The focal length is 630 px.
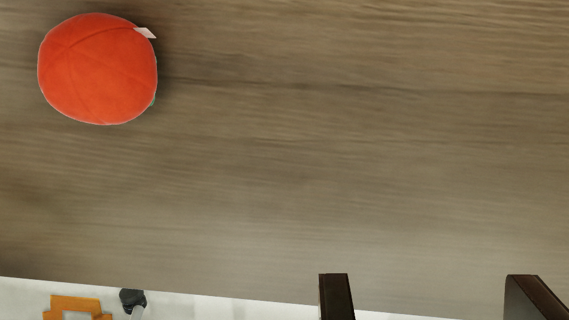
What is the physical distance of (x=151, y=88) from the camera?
29.2 cm

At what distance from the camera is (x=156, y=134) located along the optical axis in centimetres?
34.0

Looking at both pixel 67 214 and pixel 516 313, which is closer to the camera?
pixel 516 313

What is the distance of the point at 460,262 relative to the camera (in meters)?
0.376

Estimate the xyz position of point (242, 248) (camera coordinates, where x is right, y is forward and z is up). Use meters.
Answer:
(-0.025, 0.377, -0.053)

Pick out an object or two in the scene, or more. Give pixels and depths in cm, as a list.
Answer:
- red tomato toy (90, 60): 27.0 cm

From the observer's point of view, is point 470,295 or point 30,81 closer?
point 30,81

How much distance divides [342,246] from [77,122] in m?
0.166

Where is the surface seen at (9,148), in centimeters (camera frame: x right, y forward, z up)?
(-15.2, 34.8, 0.6)

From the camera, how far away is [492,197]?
35.2 centimetres

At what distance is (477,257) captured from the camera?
0.374m

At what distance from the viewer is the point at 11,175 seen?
35.7 centimetres

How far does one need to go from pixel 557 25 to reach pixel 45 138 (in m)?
0.271

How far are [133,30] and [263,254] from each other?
0.523ft

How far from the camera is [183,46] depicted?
314 millimetres

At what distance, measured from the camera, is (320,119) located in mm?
331

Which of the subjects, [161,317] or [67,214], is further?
[161,317]

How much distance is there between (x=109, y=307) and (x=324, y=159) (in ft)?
3.810
